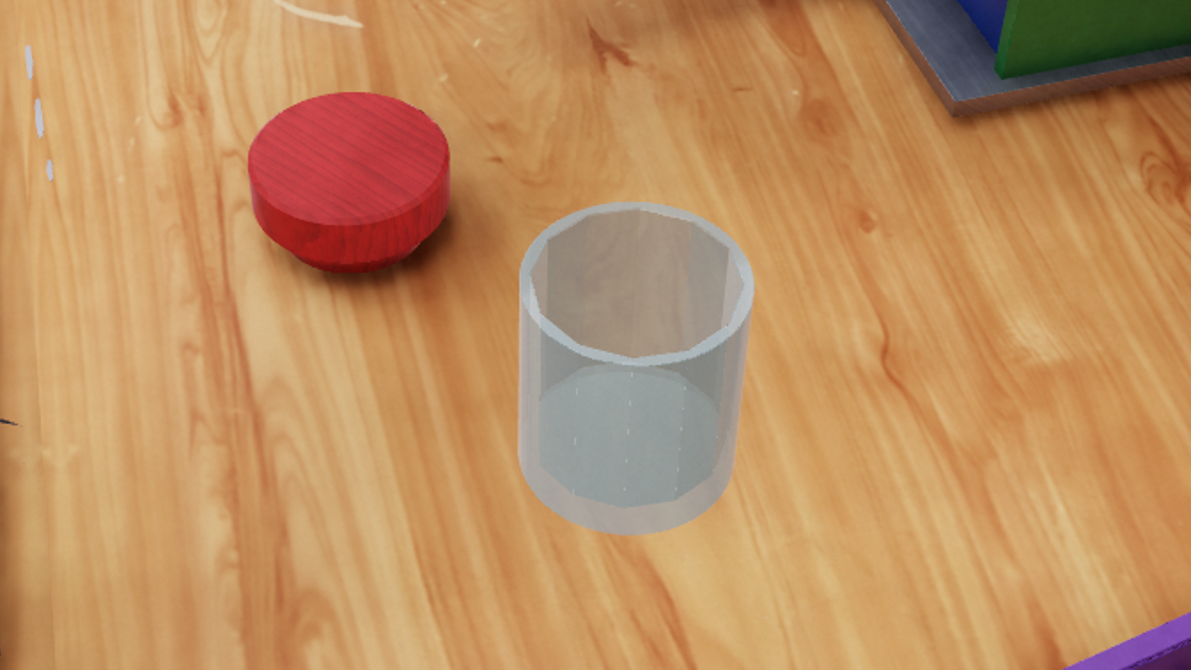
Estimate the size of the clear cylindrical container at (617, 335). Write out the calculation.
Physical size ≈ 8.8 cm
Edges: (634, 535), (638, 202)
Size in the image = √((638 - 634)² + (535 - 202)²) = 333 px
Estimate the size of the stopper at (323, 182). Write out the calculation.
Physical size ≈ 5.8 cm
Edges: (250, 182), (449, 182)
Size in the image = 449 - 250 = 199 px
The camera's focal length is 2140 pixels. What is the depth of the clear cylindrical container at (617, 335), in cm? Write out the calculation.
Depth = focal length · physical size / size in the image = 2140 · 8.8 / 333 = 56.6 cm
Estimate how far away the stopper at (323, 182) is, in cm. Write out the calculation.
Depth = focal length · physical size / size in the image = 2140 · 5.8 / 199 = 62.4 cm
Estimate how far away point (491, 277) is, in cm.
64.0
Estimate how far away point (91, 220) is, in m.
0.657
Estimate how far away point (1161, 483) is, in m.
0.585
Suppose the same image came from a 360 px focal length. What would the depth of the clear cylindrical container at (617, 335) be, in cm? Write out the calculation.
Depth = focal length · physical size / size in the image = 360 · 8.8 / 333 = 9.5 cm
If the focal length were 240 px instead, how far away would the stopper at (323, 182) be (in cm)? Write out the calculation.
Depth = focal length · physical size / size in the image = 240 · 5.8 / 199 = 7.0 cm
